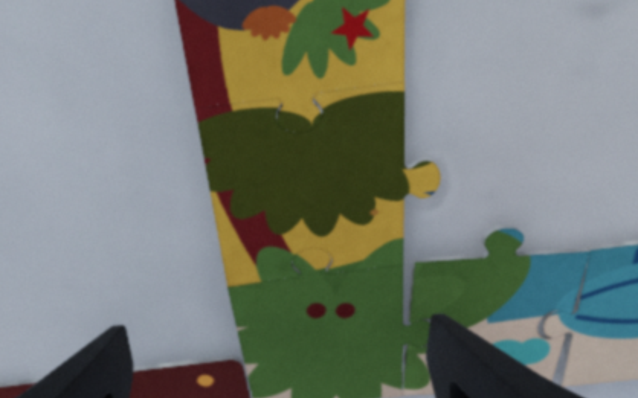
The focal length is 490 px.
Q: closer to camera: point (599, 247) or point (348, 84)? Tell me briefly.
A: Point (348, 84).
Q: How far off is point (248, 55) from whoever took this picture? Round it. Tell me briefly.
A: Looks like 12 cm.
Q: Estimate depth: point (368, 287). Round it. Tell me briefly.
A: Roughly 15 cm.
